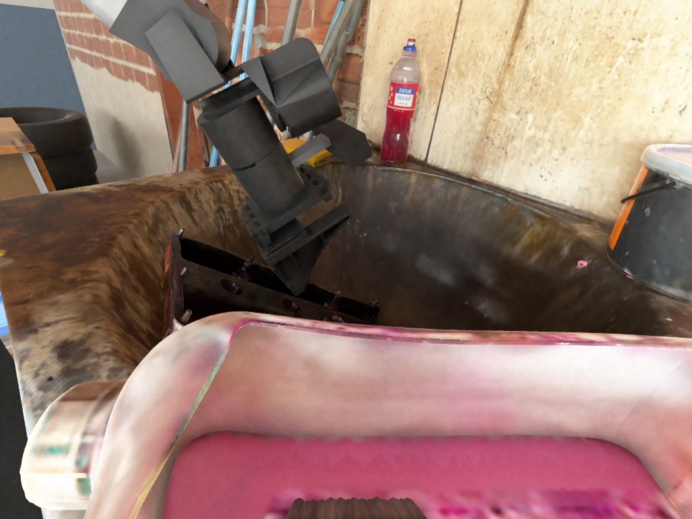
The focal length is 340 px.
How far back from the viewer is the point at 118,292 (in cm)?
34.4

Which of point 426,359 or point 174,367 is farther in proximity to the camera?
point 426,359

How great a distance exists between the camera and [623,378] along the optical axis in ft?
0.56

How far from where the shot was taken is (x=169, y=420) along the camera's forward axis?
0.09 m

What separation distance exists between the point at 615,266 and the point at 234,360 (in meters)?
0.49

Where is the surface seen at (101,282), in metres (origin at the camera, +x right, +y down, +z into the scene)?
(-0.235, 0.022, 0.324)

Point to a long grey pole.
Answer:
(182, 146)

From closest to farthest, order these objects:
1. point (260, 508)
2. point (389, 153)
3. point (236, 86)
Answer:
point (260, 508) → point (236, 86) → point (389, 153)

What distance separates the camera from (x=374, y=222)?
0.73m

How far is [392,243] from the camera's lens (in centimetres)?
72.8

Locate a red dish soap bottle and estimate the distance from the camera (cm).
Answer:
[397, 101], 65.8 cm

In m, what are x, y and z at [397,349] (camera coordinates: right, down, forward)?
(0.024, 0.041, 0.156)

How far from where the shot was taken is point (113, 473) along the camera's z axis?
3.16 inches

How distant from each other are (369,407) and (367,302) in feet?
1.75

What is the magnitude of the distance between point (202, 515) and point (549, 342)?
16.3 cm

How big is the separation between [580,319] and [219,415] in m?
0.47

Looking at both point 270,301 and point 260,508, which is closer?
point 260,508

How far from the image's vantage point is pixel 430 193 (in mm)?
701

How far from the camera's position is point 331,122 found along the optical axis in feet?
1.21
